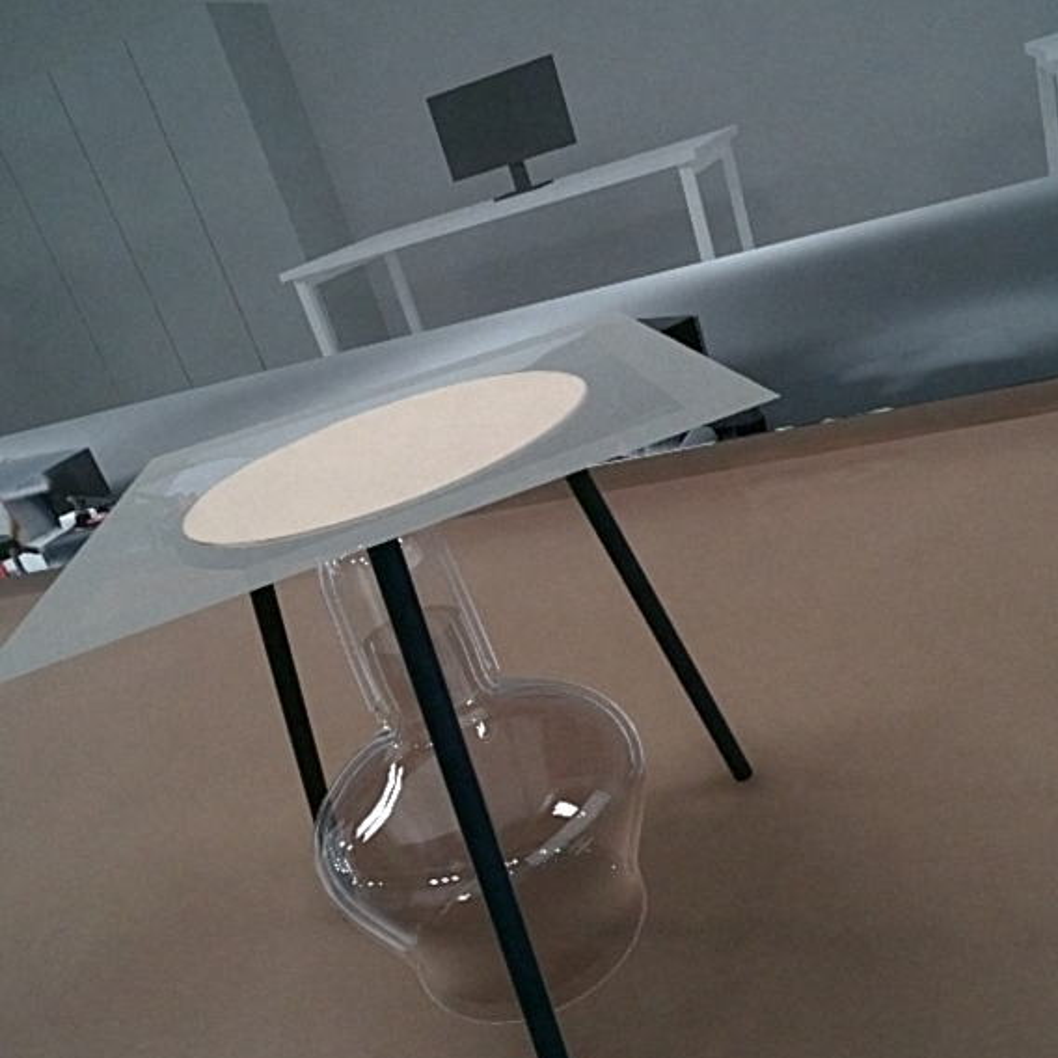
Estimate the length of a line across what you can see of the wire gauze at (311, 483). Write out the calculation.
Real size ≈ 12.8 cm
Opposite edges: (57, 577), (686, 346)
Size in pixels = √((686 − 57)² + (577 − 346)²) = 670 px
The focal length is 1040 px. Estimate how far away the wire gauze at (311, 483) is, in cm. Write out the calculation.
Distance from the camera = focal length × real size ÷ size in pixels = 1040 × 12.8 ÷ 670 = 19.9 cm
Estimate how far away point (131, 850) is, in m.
0.346
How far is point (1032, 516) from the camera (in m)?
0.372
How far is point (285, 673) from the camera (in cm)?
24.0
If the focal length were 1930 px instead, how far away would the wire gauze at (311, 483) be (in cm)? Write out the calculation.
Distance from the camera = focal length × real size ÷ size in pixels = 1930 × 12.8 ÷ 670 = 36.9 cm
